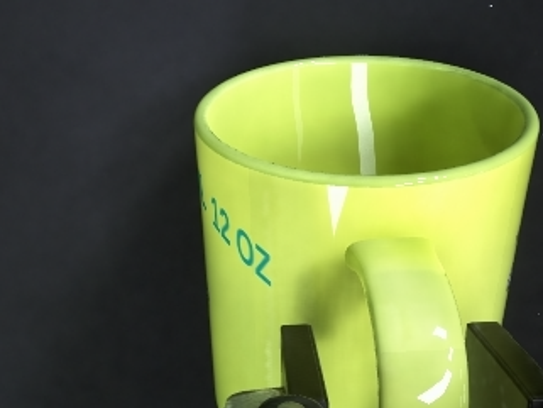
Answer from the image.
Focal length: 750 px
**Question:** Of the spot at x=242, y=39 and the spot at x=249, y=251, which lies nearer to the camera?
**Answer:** spot at x=249, y=251

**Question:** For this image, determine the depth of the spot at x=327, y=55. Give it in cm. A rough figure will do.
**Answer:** 23

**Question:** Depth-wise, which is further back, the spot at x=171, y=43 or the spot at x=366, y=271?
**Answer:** spot at x=171, y=43

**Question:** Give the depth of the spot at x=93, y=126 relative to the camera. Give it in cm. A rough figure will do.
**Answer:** 24

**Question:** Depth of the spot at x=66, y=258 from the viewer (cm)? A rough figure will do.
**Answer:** 26

